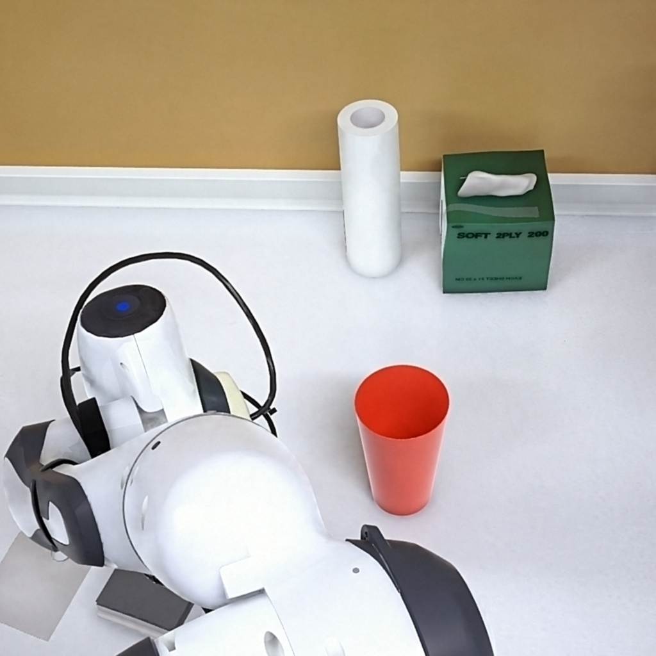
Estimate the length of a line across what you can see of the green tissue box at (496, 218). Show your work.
Actual size: about 15.5 cm
Endpoints: (494, 151), (500, 292)
Apparent size = sqrt((500 - 494)^2 + (292 - 151)^2) = 141 px
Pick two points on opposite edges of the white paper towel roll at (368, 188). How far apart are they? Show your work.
Actual size: about 6.2 cm
Endpoints: (342, 190), (400, 186)
Apparent size = sqrt((400 - 342)^2 + (190 - 186)^2) = 58 px
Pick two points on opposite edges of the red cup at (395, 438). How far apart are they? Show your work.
Actual size: about 7.9 cm
Endpoints: (360, 431), (440, 447)
Apparent size = sqrt((440 - 360)^2 + (447 - 431)^2) = 82 px
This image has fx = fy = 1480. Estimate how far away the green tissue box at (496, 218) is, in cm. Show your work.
Depth = focal length * actual size / apparent size = 1480 * 15.5 / 141 = 162.7 cm
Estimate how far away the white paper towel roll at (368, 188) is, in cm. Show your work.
Depth = focal length * actual size / apparent size = 1480 * 6.2 / 58 = 158.2 cm
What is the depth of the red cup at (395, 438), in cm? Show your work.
Depth = focal length * actual size / apparent size = 1480 * 7.9 / 82 = 142.6 cm
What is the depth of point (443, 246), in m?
1.58
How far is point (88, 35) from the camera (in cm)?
158.4
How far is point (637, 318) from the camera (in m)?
1.60
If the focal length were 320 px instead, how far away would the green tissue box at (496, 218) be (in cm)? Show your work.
Depth = focal length * actual size / apparent size = 320 * 15.5 / 141 = 35.2 cm
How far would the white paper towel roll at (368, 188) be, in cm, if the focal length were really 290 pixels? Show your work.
Depth = focal length * actual size / apparent size = 290 * 6.2 / 58 = 31.0 cm
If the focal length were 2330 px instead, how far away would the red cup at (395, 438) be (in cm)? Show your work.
Depth = focal length * actual size / apparent size = 2330 * 7.9 / 82 = 224.5 cm
